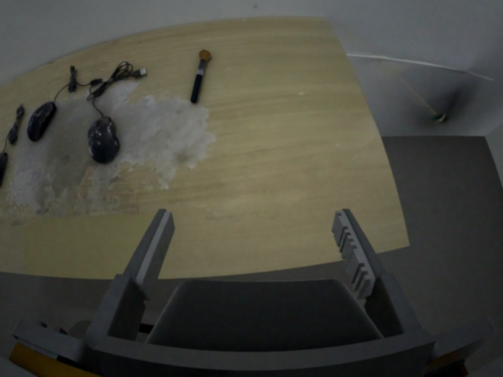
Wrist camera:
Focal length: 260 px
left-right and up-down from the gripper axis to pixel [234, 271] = 0.029 metres left, 0.234 metres down
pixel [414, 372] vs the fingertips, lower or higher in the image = lower
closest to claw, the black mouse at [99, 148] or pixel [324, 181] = pixel [324, 181]
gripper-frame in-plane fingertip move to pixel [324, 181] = 0.125 metres right, 0.133 metres down
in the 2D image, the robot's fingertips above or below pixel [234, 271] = above
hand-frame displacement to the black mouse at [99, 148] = 0.285 metres left, 0.072 metres down, 0.302 metres forward
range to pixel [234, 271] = 0.387 metres
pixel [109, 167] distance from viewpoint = 0.434 metres
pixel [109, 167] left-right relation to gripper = left
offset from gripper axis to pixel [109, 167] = 0.272 metres left, 0.110 metres down
